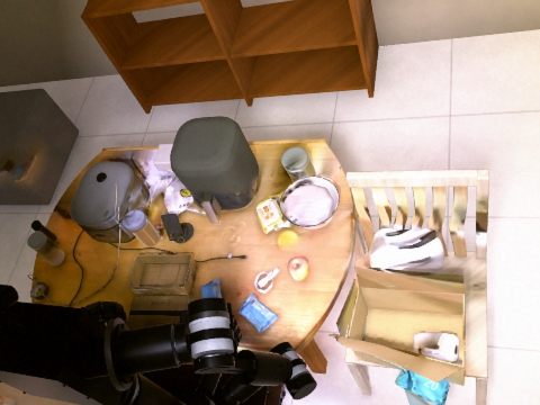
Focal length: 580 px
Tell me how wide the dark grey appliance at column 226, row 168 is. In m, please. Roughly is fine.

0.3 m

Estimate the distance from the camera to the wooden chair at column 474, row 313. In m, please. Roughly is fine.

2.0 m

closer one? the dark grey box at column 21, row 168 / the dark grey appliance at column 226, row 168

the dark grey appliance

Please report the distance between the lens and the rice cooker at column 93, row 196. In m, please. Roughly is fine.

2.2 m

